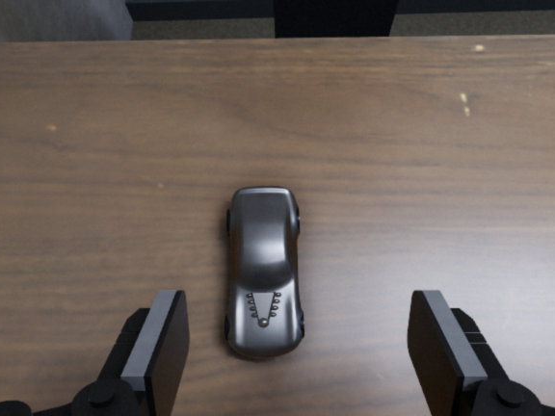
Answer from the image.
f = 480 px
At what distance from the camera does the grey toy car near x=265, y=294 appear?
~7.8 in.
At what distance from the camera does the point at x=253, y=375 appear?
~8.0 in.
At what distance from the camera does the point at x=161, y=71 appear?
~10.1 in.
